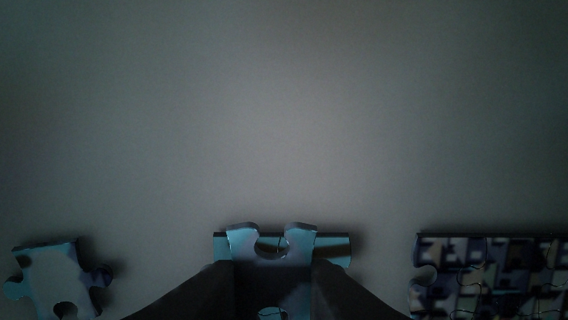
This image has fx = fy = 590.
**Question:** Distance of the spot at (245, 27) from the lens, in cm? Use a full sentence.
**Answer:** The camera is separated from the spot at (245, 27) by 11.4 cm.

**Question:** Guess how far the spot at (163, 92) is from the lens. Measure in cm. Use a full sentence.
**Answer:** Measured from the camera, the spot at (163, 92) is 11.9 cm away.

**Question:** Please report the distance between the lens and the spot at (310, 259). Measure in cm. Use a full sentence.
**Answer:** Relative to the camera, the spot at (310, 259) sits at a depth of 9.7 cm.

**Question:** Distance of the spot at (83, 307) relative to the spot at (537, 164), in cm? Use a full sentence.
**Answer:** The vector from the spot at (537, 164) to the spot at (83, 307) has a length of 10.5 cm.

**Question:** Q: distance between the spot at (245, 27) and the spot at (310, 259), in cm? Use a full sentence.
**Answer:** Measured in 3D, the distance from the spot at (245, 27) to the spot at (310, 259) is 4.7 cm.

